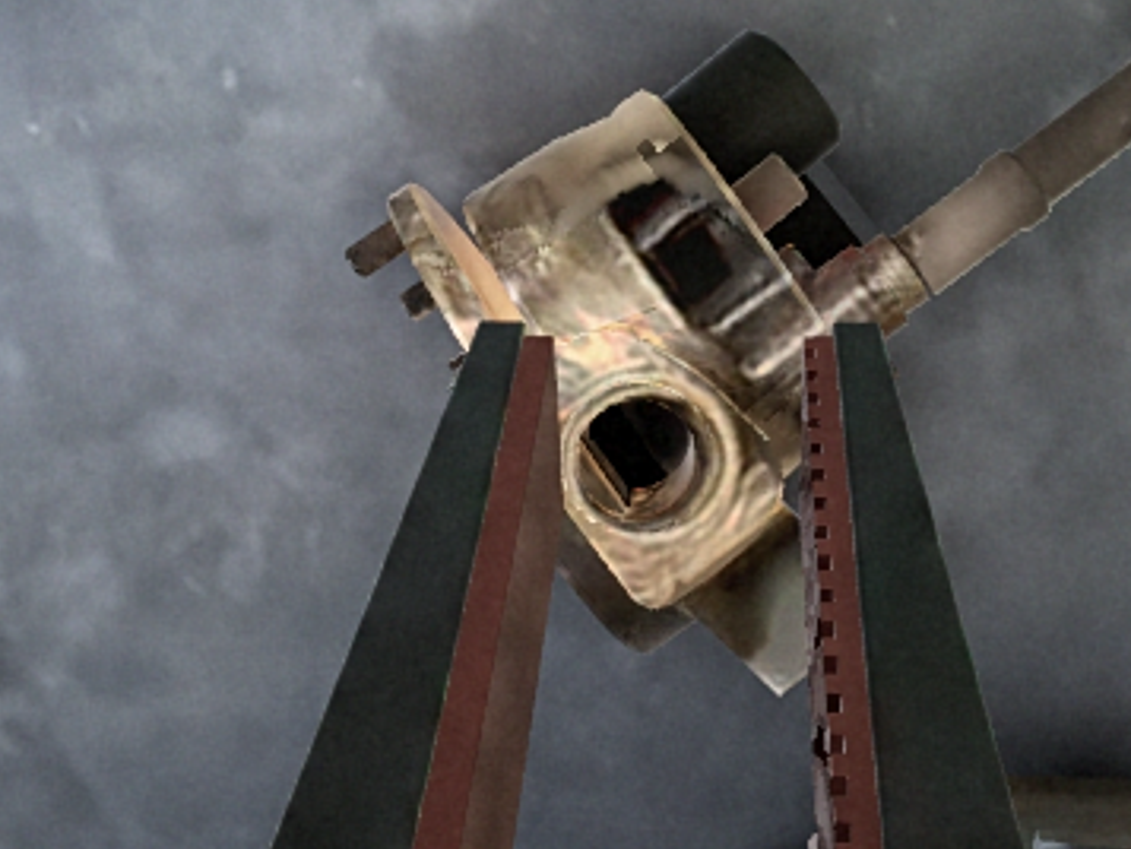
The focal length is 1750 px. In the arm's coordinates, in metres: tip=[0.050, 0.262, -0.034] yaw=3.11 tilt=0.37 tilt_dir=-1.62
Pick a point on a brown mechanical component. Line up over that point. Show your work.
Brown mechanical component: pixel (673, 286)
Going straight down, the gripper lands at: (686, 375)
Error right in the image ≈ -0.001 m
Error up in the image ≈ 0.010 m
Image right, in the arm's axes = (cos(yaw), sin(yaw)) = (cos(3.11), sin(3.11)) = (-1.000, 0.032)
Image up, in the arm's axes = (-sin(yaw), cos(yaw)) = (-0.032, -1.000)
Move = error right * image right + error up * image up = -0.001 * (-1.000, 0.032) + 0.010 * (-0.032, -1.000) = (0.001, -0.010) m
Target = tip + move = (0.050, 0.262) + (0.001, -0.010) = (0.051, 0.252) m
Distance to move = sqrt(0.001^2 + (-0.010)^2) = 0.010 m
Already lined up (within 0.02 m)? 0.010 < 0.02, so yes
